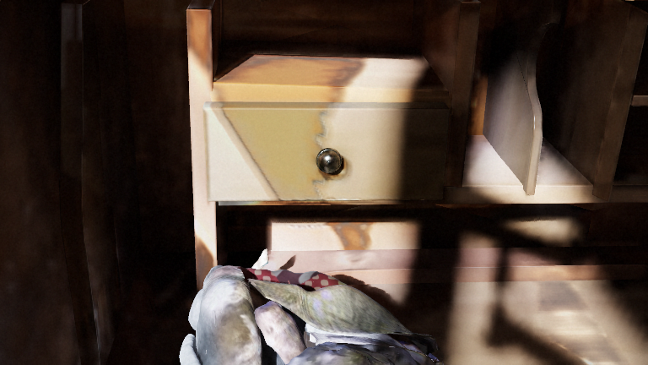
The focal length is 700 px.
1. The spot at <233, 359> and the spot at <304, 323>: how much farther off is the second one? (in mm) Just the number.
92
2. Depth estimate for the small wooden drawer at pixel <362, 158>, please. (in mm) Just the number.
577
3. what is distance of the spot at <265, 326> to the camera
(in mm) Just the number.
532
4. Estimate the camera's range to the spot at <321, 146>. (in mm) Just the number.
570
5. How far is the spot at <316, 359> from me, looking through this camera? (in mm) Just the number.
523
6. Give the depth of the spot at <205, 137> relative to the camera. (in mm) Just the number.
559
